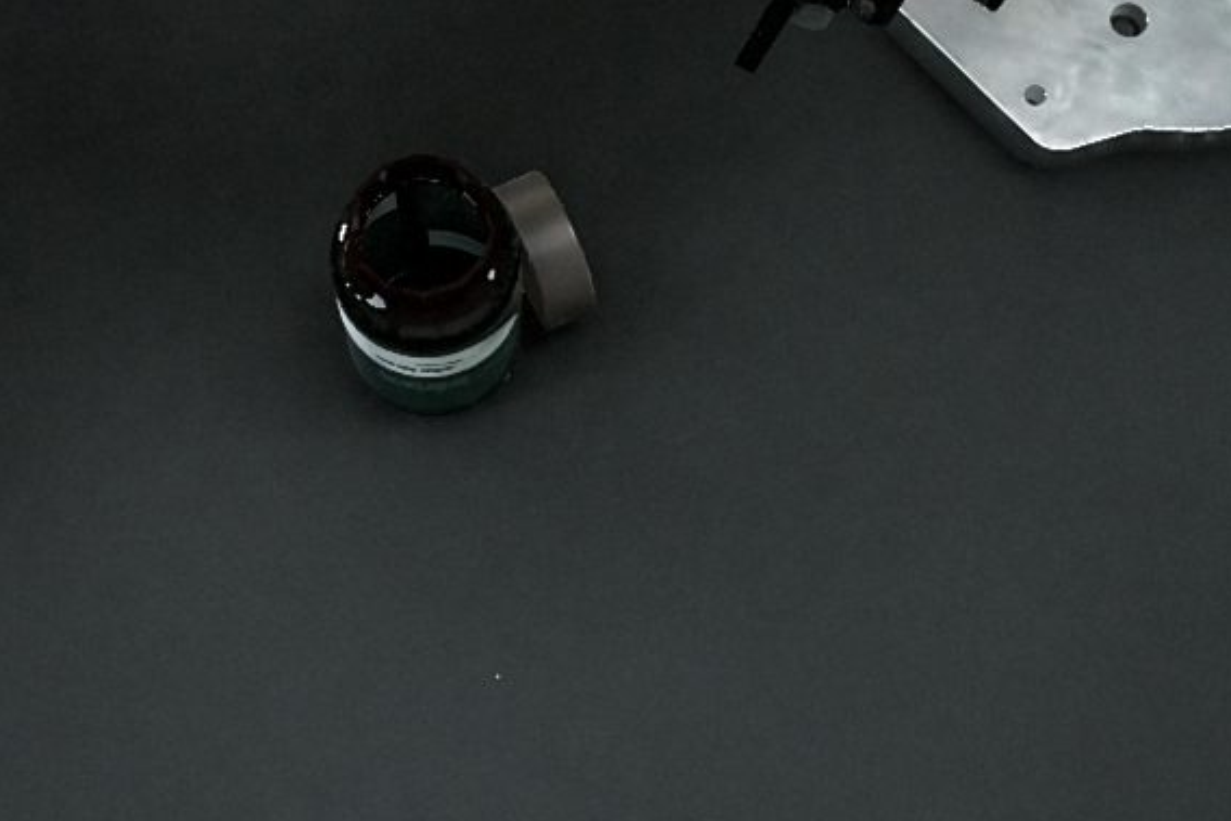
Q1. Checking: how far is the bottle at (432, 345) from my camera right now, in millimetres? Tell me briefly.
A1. I'd estimate 677 millimeters.

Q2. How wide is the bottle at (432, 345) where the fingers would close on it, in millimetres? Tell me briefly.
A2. Close to 62 millimeters.

